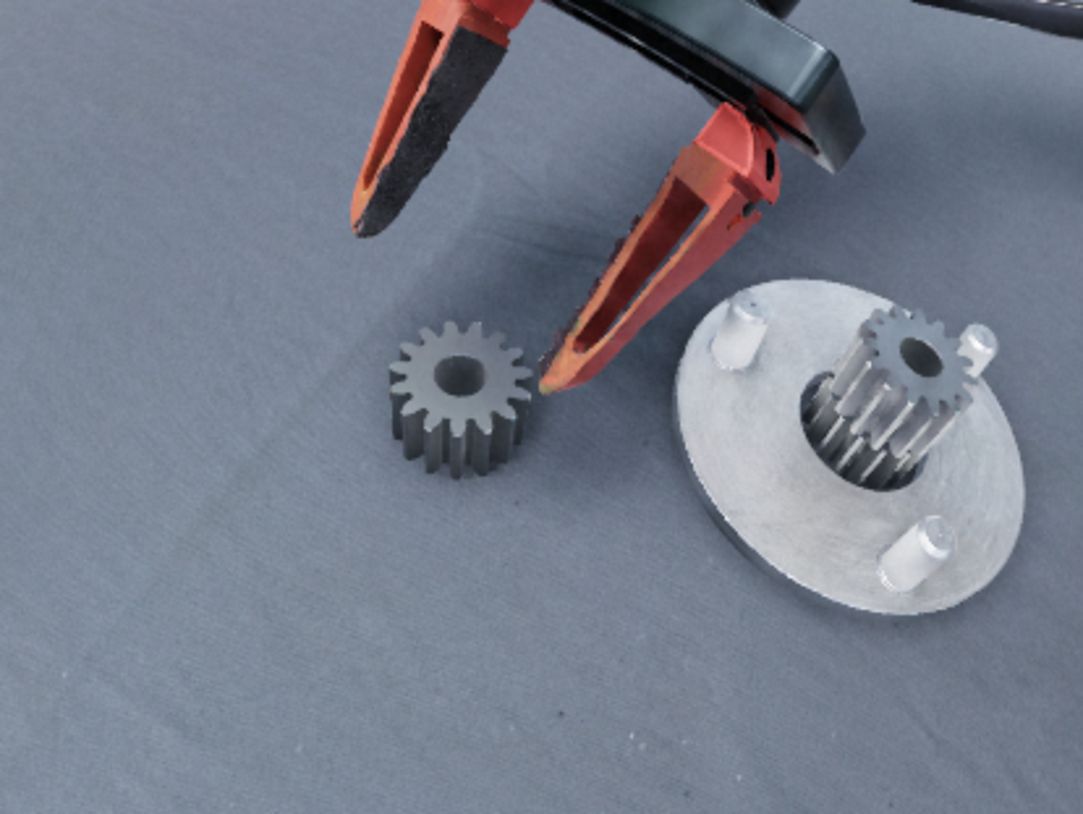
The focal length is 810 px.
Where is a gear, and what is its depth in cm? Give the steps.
Pixel: (485, 414)
Edge pixels: (461, 335), (461, 475)
Span in pixels = 475 - 335 = 140 px
Real span: about 4.2 cm
Distance = focal length * real span / span in pixels = 810 * 4.2 / 140 = 24.3 cm
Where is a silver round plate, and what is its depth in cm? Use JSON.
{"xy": [723, 412], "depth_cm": 26.0}
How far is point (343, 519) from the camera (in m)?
0.237
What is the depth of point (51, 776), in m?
0.190
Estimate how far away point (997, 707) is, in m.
0.228
